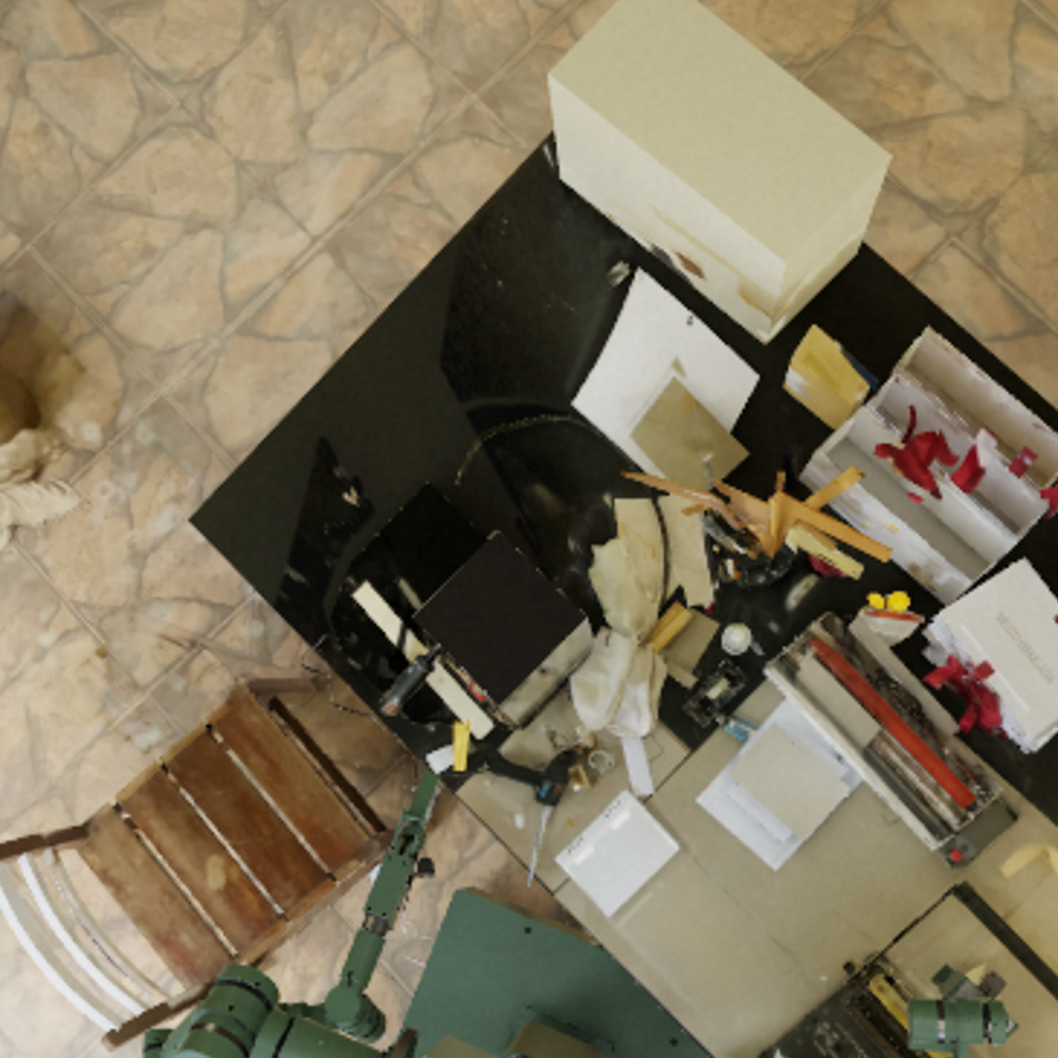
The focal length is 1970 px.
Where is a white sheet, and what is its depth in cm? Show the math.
Position in the image: (659, 392)
Opposite edges: (608, 337), (742, 460)
Span in pixels = √((742 − 608)² + (460 − 337)²) = 182 px
Actual span ≈ 28.7 cm
Depth = focal length × actual span / span in pixels = 1970 × 28.7 / 182 = 310.7 cm
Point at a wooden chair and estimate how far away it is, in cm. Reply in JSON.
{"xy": [244, 804], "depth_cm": 349.1}
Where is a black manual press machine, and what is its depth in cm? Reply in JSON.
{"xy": [871, 1024], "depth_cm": 286.2}
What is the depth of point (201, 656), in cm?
400.5
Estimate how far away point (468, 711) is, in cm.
305.7
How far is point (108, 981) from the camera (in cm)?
318.3
